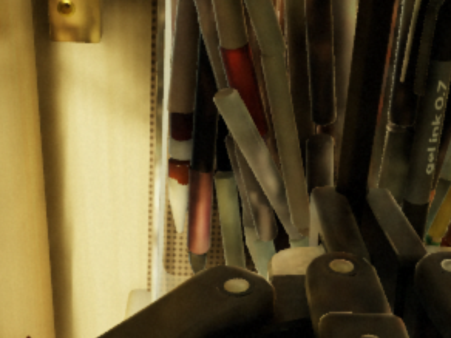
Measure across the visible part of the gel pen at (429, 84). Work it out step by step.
Real size ~ 1.4 cm
Opposite edges: (414, 82), (449, 88)
Size in the image = sqrt((449 - 414)**2 + (88 - 82)**2) = 36 px
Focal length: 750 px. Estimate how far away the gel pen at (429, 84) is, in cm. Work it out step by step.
Depth = focal length * real size / size in the image = 750 * 1.4 / 36 = 29.2 cm
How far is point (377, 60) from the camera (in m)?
0.142
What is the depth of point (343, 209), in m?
0.155
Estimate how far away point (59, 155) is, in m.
0.333
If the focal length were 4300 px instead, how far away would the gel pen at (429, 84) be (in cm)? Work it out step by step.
Depth = focal length * real size / size in the image = 4300 * 1.4 / 36 = 167.2 cm
